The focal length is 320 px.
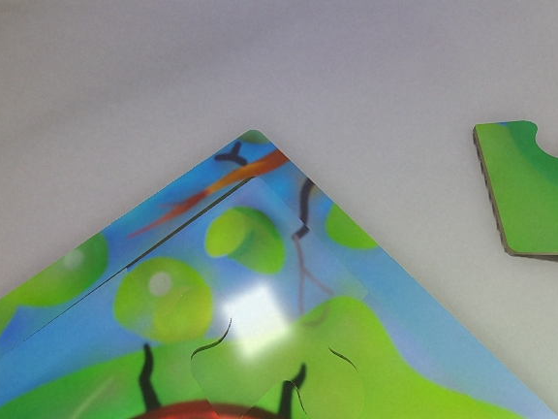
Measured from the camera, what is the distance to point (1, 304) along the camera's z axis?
0.07 metres

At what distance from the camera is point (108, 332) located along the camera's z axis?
0.224 ft

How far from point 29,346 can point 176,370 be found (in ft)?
0.11

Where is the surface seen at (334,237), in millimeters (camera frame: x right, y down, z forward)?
(14, 7, 81)

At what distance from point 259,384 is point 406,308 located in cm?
3.7

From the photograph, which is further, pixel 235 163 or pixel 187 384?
pixel 235 163

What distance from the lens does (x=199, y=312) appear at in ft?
0.23

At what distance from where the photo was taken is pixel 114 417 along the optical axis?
2.41 inches

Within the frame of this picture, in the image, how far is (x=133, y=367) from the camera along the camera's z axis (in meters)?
0.07

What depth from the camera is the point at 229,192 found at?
0.09 meters

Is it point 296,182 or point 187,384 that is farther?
point 296,182

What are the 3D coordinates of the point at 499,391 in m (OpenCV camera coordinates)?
(0.045, 0.037, 0.068)

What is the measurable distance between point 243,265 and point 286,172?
1.15 inches

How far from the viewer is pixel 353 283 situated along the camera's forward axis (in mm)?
76

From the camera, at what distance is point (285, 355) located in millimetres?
68

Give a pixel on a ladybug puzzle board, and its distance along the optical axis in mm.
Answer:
[231, 171], 89 mm
